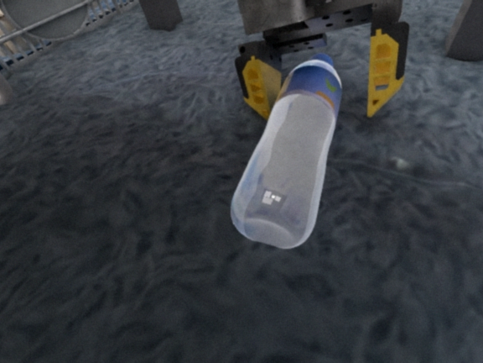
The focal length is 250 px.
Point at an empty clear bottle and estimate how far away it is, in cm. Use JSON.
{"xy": [292, 138], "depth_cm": 17.5}
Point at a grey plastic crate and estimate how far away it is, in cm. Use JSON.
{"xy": [44, 22], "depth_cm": 39.4}
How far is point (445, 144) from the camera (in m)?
0.222
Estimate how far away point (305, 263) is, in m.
0.166
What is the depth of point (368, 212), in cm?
19.4
